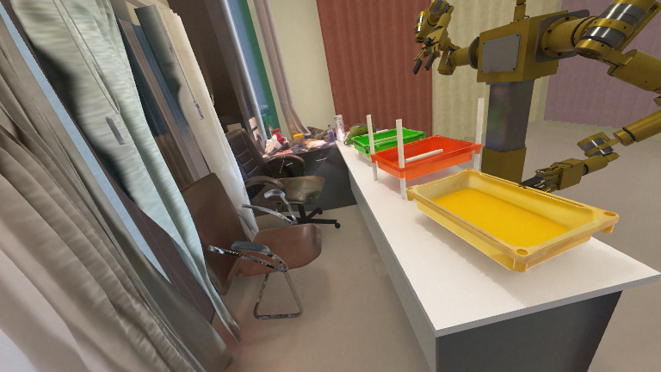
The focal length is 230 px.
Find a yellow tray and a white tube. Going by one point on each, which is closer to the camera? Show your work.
Yellow tray: at (495, 217), depth: about 75.7 cm
White tube: at (479, 106), depth: about 103.6 cm
Compare the depths: 75.7 < 103.6
Closer to the camera: yellow tray
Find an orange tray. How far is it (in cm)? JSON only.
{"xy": [452, 154], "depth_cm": 107.0}
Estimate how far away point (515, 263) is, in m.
0.53
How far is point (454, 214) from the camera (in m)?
0.68
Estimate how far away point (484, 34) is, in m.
1.23
